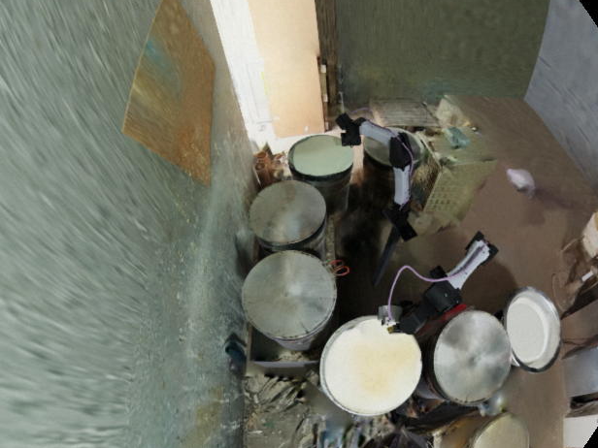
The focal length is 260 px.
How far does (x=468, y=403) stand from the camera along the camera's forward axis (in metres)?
0.66

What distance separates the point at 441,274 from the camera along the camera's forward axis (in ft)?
3.46

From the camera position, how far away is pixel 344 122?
1.14 m

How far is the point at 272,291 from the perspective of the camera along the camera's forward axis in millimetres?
1022

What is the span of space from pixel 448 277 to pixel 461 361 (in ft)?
1.55

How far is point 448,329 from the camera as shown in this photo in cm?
84.2

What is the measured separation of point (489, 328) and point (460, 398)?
12.14 inches

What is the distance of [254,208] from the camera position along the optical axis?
4.211 feet

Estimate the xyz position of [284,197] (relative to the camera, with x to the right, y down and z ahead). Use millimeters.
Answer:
(-71, -135, 1305)

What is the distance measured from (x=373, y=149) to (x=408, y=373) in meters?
1.20

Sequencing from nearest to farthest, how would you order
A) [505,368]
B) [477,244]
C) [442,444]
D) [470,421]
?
1. [477,244]
2. [505,368]
3. [470,421]
4. [442,444]

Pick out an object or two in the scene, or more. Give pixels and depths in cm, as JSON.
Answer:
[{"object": "round metal drum", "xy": [484, 352], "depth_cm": 76.2}, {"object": "thin cream sheet", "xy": [362, 386], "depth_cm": 78.0}, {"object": "large metal bowl", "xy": [544, 334], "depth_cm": 90.3}]

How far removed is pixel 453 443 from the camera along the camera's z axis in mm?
730

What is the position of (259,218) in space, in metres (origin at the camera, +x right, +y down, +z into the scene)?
(-0.190, -0.026, 1.245)

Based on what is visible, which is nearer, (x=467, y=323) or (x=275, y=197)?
(x=467, y=323)

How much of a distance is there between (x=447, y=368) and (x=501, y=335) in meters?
0.30

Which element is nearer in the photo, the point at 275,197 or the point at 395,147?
the point at 395,147

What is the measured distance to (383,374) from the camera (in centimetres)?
79.5
